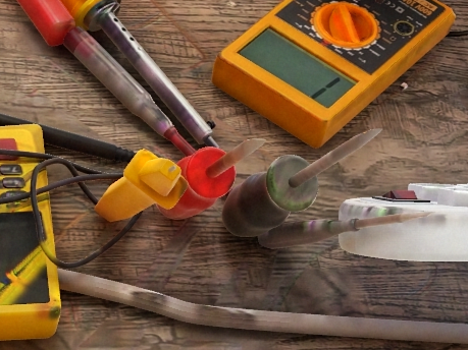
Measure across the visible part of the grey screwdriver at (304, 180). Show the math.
True size ≈ 2.3 cm
Endpoints: (288, 154), (315, 196)
Size in the image = sqrt((315 - 288)^2 + (196 - 154)^2) = 50 px
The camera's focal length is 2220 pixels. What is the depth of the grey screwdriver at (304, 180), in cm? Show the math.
Distance from the camera = focal length * true size / size in the image = 2220 * 2.3 / 50 = 102.1 cm
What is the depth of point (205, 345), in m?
1.052
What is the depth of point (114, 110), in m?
1.148
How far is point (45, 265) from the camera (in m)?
1.044
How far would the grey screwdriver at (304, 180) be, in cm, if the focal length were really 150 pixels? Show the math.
Distance from the camera = focal length * true size / size in the image = 150 * 2.3 / 50 = 6.9 cm
